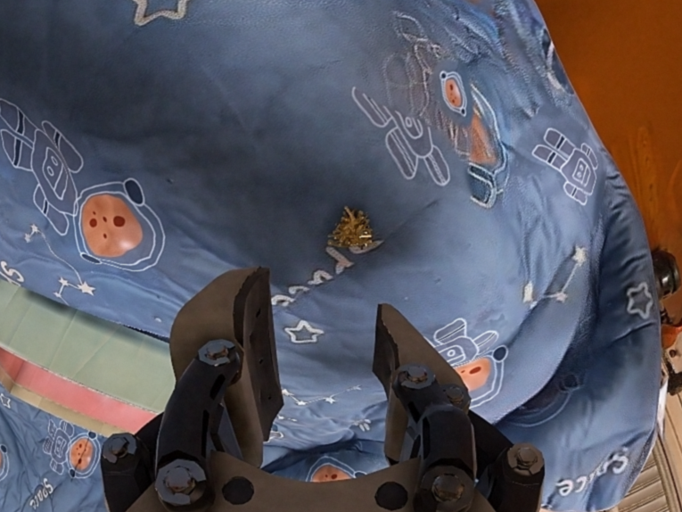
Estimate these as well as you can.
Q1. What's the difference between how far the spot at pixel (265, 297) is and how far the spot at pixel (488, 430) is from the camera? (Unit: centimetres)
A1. 2.6 centimetres.

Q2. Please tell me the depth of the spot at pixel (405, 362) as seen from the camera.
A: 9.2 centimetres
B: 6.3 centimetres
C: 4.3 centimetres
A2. A: 9.2 centimetres

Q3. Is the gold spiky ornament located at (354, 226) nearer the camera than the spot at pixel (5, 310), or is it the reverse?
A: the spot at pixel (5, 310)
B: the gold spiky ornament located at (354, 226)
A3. B: the gold spiky ornament located at (354, 226)

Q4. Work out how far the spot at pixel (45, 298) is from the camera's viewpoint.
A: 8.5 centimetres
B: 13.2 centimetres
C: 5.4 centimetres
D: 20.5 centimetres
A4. D: 20.5 centimetres

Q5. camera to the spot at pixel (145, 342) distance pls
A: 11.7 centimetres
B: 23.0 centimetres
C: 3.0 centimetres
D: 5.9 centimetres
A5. B: 23.0 centimetres

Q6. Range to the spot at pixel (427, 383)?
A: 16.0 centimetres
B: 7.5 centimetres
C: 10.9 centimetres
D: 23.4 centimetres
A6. B: 7.5 centimetres

